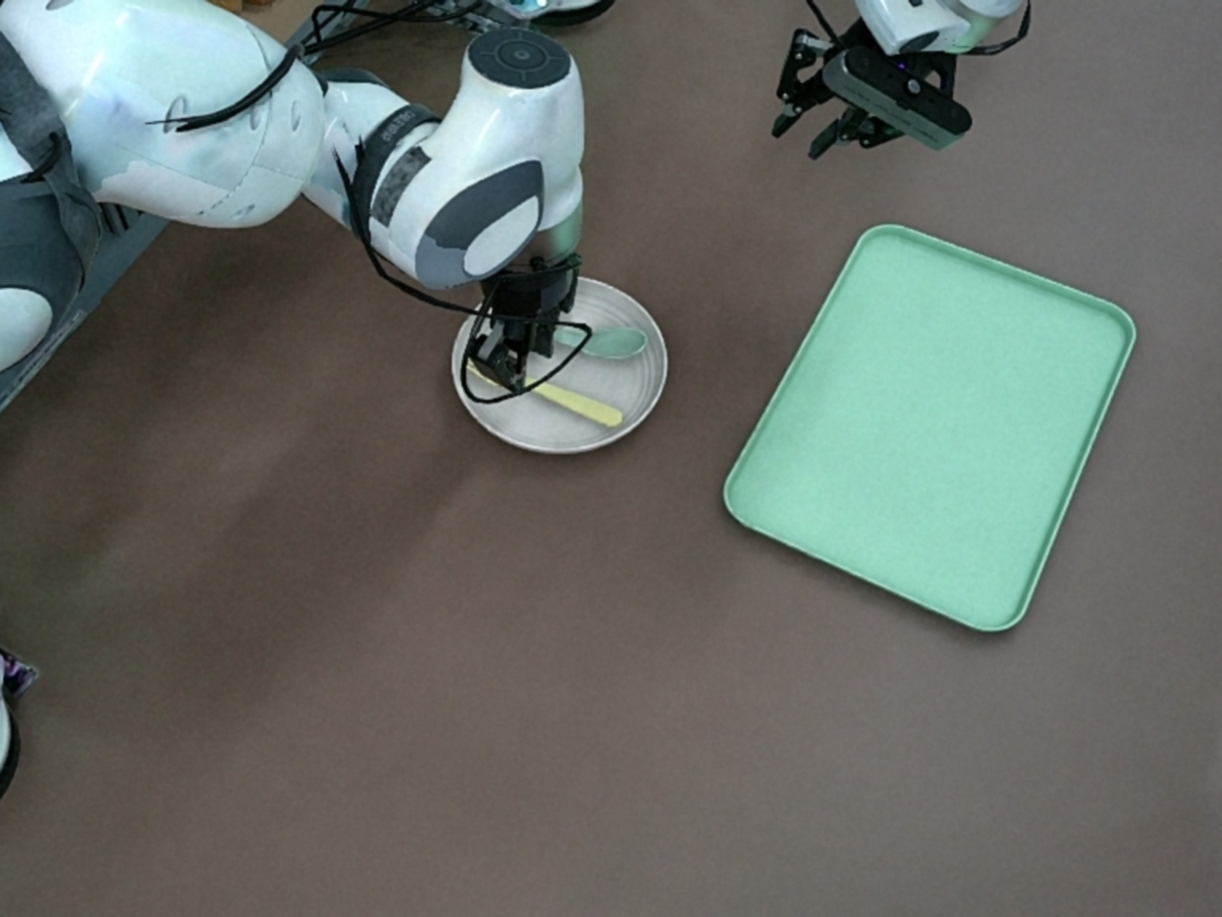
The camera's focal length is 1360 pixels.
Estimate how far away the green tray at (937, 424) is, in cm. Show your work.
Physical size ≈ 27.0 cm
Edges: (790, 364), (1077, 480)
Apparent size = sqrt((1077 - 790)^2 + (480 - 364)^2) = 310 px
Distance from the camera = focal length * physical size / apparent size = 1360 * 27.0 / 310 = 118.5 cm
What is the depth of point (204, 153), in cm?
65.3
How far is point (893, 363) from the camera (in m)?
1.273
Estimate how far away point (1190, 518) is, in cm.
118.1
